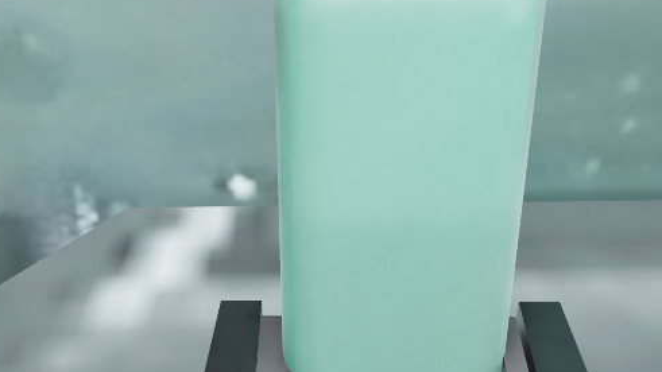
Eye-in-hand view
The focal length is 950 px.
Tell me the distance between the camera and the green rectangular block located at (362, 119).
[1] 22 mm
[2] 40 mm
[3] 73 mm
[4] 134 mm
Answer:
3
From where this photo was taken, how far away is the point at (376, 258)?
[1] 291 mm
[2] 79 mm
[3] 152 mm
[4] 558 mm
Answer:
2
How far off is the green rectangular block located at (362, 119) from the point at (620, 219)?
[1] 196 mm
[2] 359 mm
Answer:
1
Depth reading at the point at (446, 15)?
[1] 17 mm
[2] 34 mm
[3] 69 mm
Answer:
3
The point at (557, 266) is how far from the camera?
[1] 393 mm
[2] 230 mm
[3] 135 mm
Answer:
2
How much deeper does the point at (620, 219) sit in the image than the point at (436, 278)?
[1] 91 mm
[2] 174 mm
[3] 636 mm
[4] 332 mm
Answer:
2
Let me know the depth of the point at (117, 271).
[1] 226 mm
[2] 22 mm
[3] 48 mm
[4] 104 mm
Answer:
1
